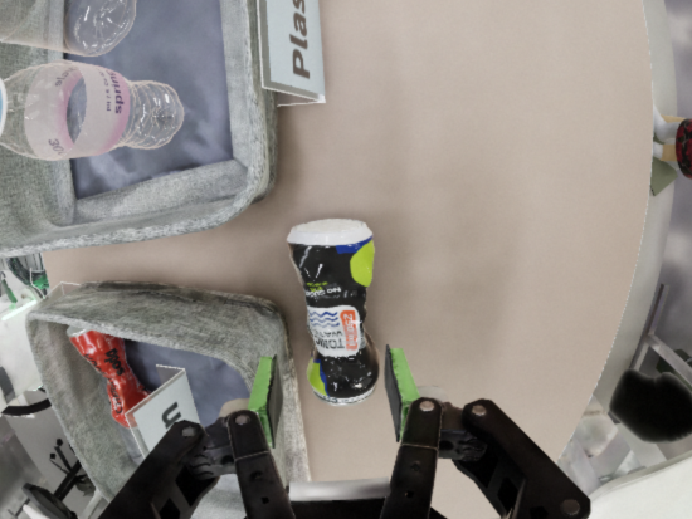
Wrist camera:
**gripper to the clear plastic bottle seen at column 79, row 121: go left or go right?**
left

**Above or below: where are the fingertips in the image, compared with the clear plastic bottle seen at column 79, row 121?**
below

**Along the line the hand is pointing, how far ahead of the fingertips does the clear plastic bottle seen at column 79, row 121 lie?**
10 millimetres

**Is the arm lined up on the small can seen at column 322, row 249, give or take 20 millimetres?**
nope

